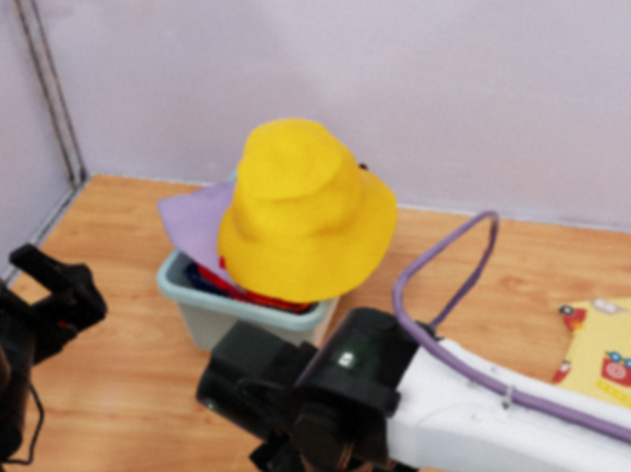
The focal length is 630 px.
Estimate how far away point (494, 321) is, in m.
0.938
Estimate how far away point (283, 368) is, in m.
0.412
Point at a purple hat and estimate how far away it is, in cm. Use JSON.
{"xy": [194, 220], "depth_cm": 77.9}
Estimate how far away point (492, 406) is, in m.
0.333
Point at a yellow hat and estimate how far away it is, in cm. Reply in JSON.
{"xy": [281, 204], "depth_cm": 70.6}
